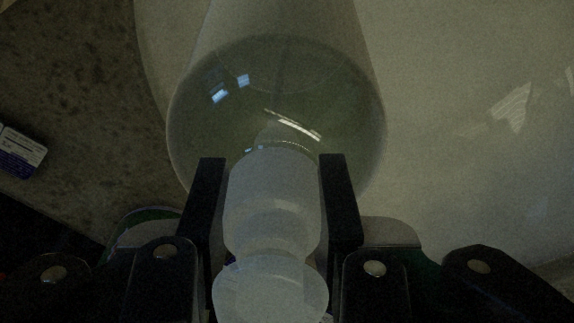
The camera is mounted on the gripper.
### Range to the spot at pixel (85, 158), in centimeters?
Maybe 33.0 centimeters.

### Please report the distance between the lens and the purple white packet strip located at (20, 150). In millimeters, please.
It's about 316 millimeters away.

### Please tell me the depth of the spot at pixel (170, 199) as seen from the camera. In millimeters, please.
Maybe 353 millimeters.

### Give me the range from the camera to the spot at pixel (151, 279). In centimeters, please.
Roughly 8.3 centimeters.

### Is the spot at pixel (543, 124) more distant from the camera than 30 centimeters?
Yes

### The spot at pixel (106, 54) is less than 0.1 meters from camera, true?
No

